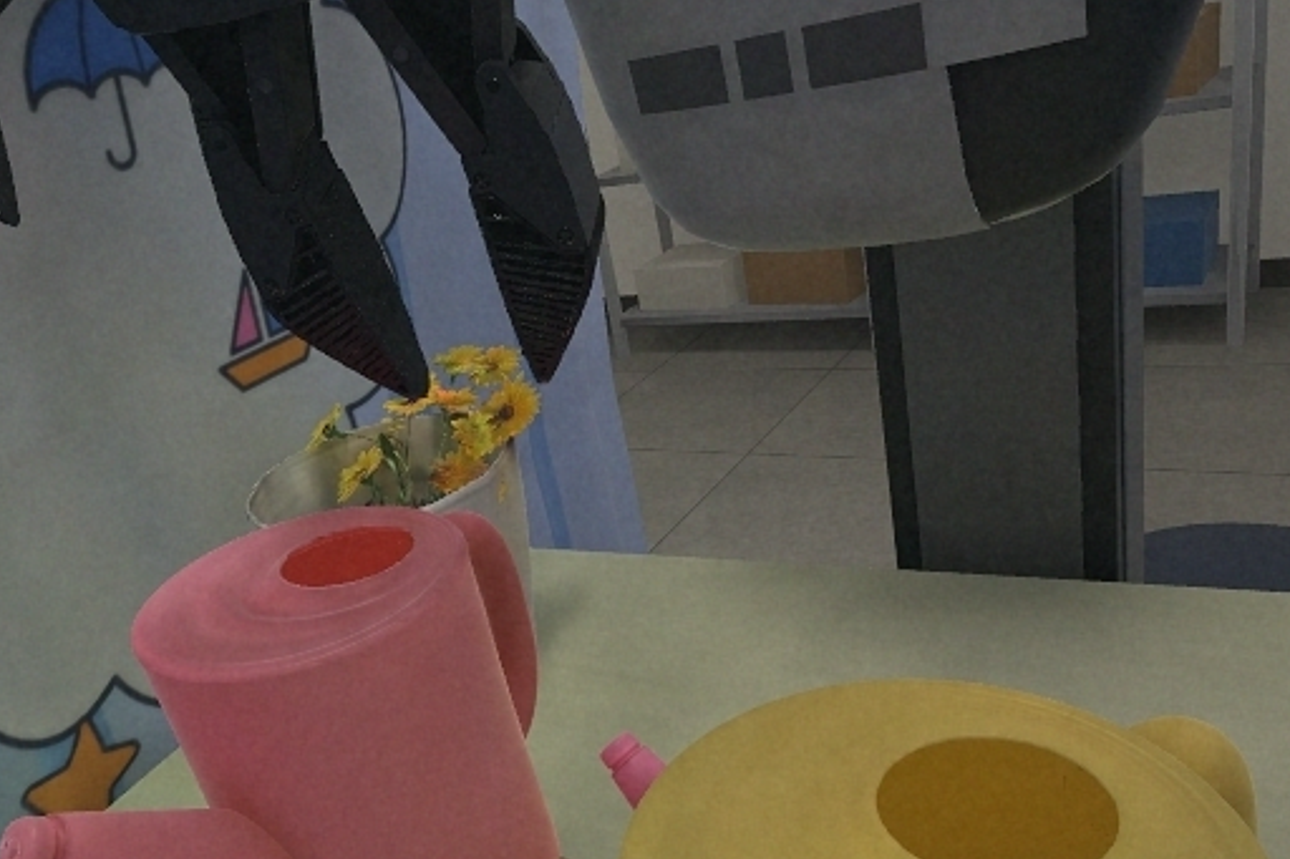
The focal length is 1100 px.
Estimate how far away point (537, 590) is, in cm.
82.3
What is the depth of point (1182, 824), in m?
0.166
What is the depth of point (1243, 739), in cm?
52.7
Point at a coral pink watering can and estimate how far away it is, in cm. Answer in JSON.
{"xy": [399, 671], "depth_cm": 27.9}
